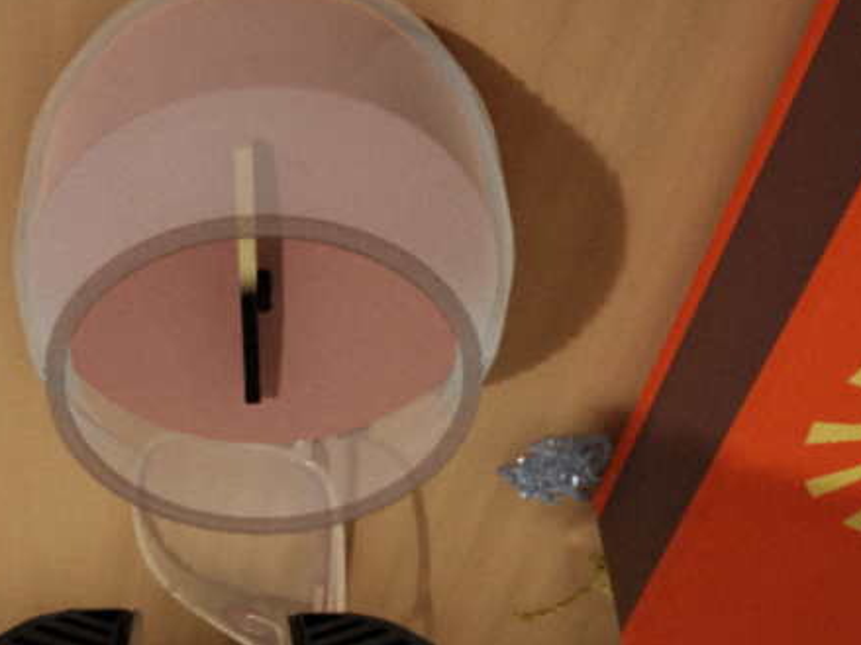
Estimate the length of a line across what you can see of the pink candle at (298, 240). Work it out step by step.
True span ≈ 6.3 cm
Endpoints: (15, 293), (507, 201)
Apparent span = √((507 - 15)² + (293 - 201)²) = 501 px
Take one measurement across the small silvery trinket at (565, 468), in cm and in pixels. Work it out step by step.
True span ≈ 1.9 cm
Endpoints: (503, 476), (605, 464)
Apparent span = √((605 - 503)² + (476 - 464)²) = 103 px
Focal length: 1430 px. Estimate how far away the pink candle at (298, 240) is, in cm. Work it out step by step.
Depth = focal length · true span / apparent span = 1430 · 6.3 / 501 = 18.0 cm
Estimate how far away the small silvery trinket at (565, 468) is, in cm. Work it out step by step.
Depth = focal length · true span / apparent span = 1430 · 1.9 / 103 = 26.4 cm
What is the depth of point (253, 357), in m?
0.200
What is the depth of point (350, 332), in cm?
20.2
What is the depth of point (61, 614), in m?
0.139
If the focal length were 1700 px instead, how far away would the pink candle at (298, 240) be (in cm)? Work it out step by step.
Depth = focal length · true span / apparent span = 1700 · 6.3 / 501 = 21.4 cm
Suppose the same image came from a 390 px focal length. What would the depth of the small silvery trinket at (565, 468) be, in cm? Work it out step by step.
Depth = focal length · true span / apparent span = 390 · 1.9 / 103 = 7.2 cm
